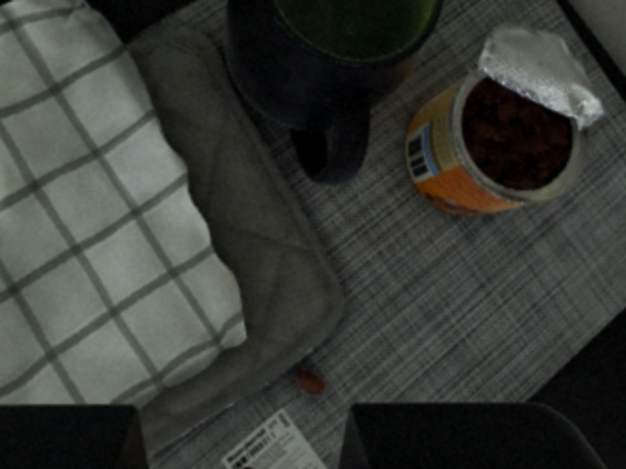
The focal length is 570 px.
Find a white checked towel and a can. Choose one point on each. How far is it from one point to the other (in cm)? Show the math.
White checked towel: at (63, 229), depth ≈ 29.4 cm
Can: at (563, 100), depth ≈ 31.5 cm
Difference across the image ≈ 28.0 cm
Depth difference = 31.5 - 29.4 = 2.1 cm
Distance = √(difference across the image² + depth difference²) = √(28.0² + 2.1²) = 28.1 cm
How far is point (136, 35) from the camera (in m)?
0.342
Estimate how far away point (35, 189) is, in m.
0.292
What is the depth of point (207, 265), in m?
0.298
